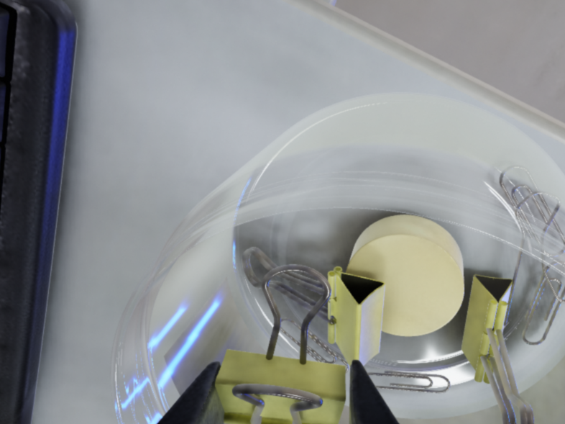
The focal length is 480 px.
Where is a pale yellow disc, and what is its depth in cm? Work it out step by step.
Position in the image: (428, 296)
Opposite edges: (379, 221), (442, 326)
Apparent size = √((442 - 379)² + (326 - 221)²) = 122 px
Physical size ≈ 3.3 cm
Depth = focal length · physical size / apparent size = 480 · 3.3 / 122 = 13.0 cm
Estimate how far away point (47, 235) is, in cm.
15.4
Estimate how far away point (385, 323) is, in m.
0.134
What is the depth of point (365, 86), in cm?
12.5
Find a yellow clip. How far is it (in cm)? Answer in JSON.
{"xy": [247, 387], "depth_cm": 7.5}
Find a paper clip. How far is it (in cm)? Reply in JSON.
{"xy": [415, 374], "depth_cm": 15.5}
